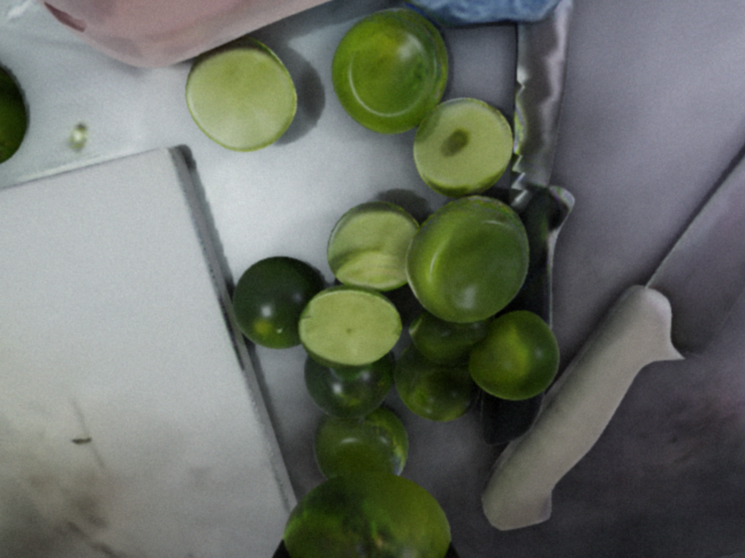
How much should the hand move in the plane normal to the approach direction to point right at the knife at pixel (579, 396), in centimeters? right: 10.1 cm, then down: 1.5 cm
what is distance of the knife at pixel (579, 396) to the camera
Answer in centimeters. approximately 18.6 cm
